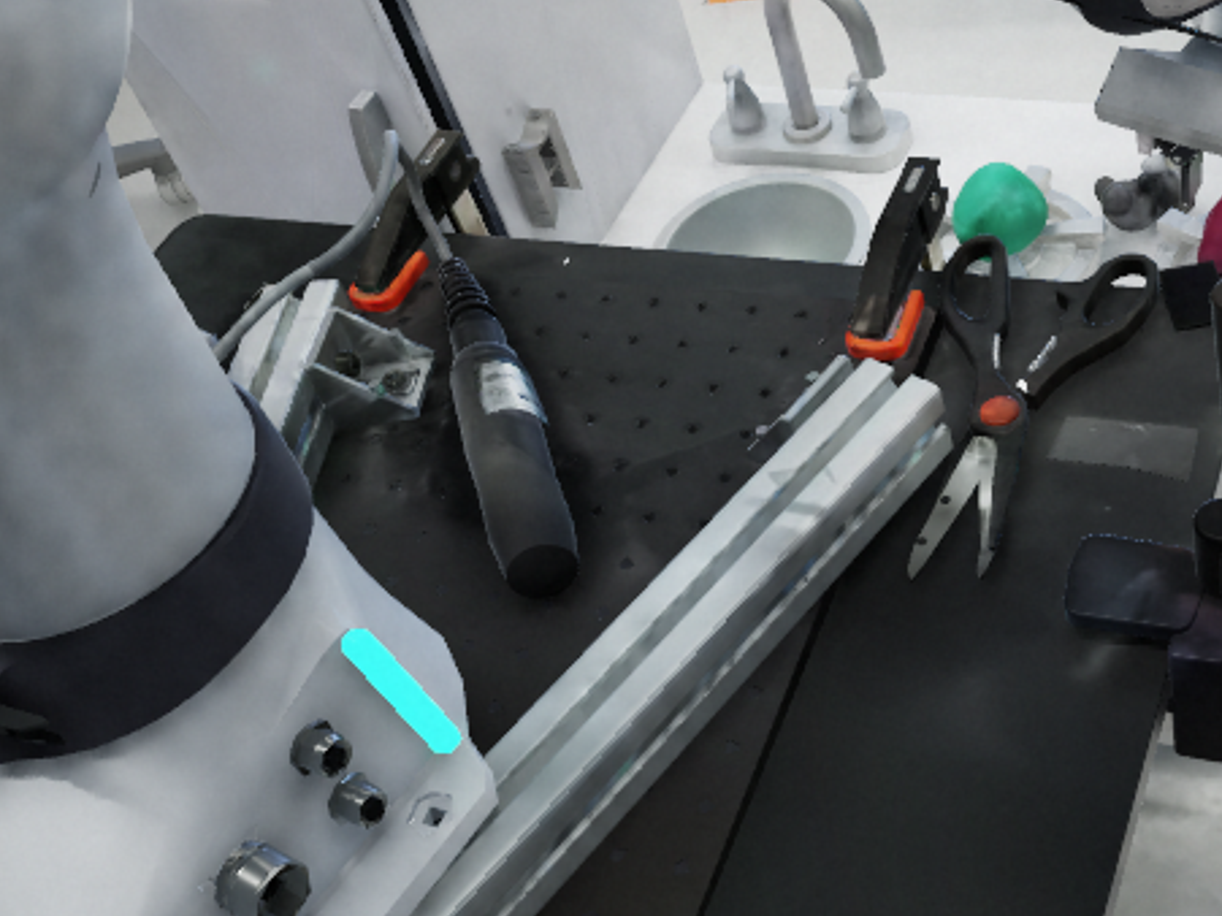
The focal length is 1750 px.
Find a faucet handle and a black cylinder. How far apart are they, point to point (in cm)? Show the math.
Faucet handle: at (751, 109), depth ≈ 132.3 cm
Black cylinder: at (527, 472), depth ≈ 72.3 cm
Gap in the image plane ≈ 28.3 cm
Depth gap = 132.3 - 72.3 = 60.0 cm
Total distance = sqrt(gap in the image plane^2 + depth gap^2) = sqrt(28.3^2 + 60.0^2) = 66.3 cm
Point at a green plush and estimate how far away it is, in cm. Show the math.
Position in the image: (1017, 204)
Edge pixels: (956, 196), (1048, 217)
Span in pixels = sqrt((1048 - 956)^2 + (217 - 196)^2) = 94 px
Real span ≈ 6.2 cm
Depth = focal length * real span / span in pixels = 1750 * 6.2 / 94 = 115.4 cm
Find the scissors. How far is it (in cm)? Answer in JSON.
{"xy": [995, 415], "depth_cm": 73.1}
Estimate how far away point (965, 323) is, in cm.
77.7
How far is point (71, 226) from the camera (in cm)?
41.4
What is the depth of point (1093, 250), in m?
1.17
